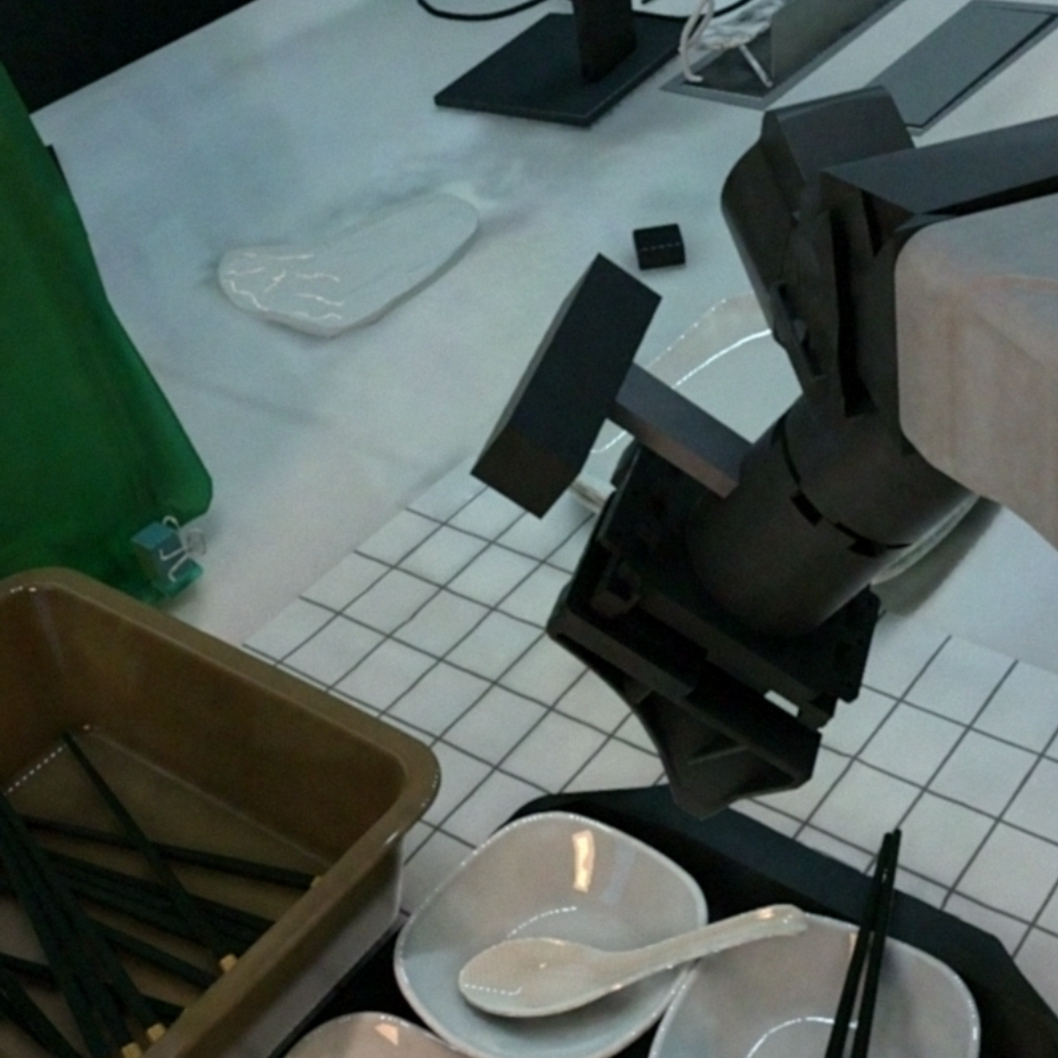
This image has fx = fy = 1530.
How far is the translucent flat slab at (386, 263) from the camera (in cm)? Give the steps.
Real size ~ 19.3 cm
Endpoints: (236, 307), (478, 237)
Size in the image = sqrt((478 - 236)**2 + (307 - 237)**2) = 252 px
Distance = focal length * real size / size in the image = 1530 * 19.3 / 252 = 117.2 cm
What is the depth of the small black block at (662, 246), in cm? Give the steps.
Real size ~ 3.8 cm
Endpoints: (634, 250), (684, 243)
Size in the image = sqrt((684 - 634)**2 + (250 - 243)**2) = 50 px
Distance = focal length * real size / size in the image = 1530 * 3.8 / 50 = 116.3 cm
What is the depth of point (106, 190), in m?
1.344
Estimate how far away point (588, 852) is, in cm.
71.6
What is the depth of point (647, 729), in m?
0.520
